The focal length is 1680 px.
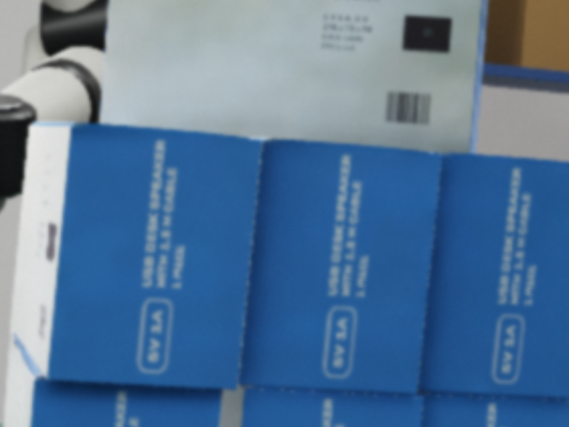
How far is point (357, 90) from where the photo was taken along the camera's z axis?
79.7cm

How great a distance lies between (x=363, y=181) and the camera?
2.426 feet

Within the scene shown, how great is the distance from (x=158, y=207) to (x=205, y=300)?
0.146ft

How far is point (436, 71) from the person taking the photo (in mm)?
792

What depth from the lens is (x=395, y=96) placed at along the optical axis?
79.5 cm

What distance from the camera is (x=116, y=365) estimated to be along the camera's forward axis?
703 mm

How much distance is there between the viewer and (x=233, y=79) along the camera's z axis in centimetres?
80.6

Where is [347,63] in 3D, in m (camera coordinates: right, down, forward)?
(0.030, -0.071, 0.798)

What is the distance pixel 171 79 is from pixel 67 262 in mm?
148

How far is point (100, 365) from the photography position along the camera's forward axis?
70.2 centimetres

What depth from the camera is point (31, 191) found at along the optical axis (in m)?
0.810

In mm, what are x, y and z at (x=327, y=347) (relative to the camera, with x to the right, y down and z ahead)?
(18, 59, 742)

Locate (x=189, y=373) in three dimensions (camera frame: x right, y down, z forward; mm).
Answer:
(-40, 68, 711)

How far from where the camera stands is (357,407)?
751mm
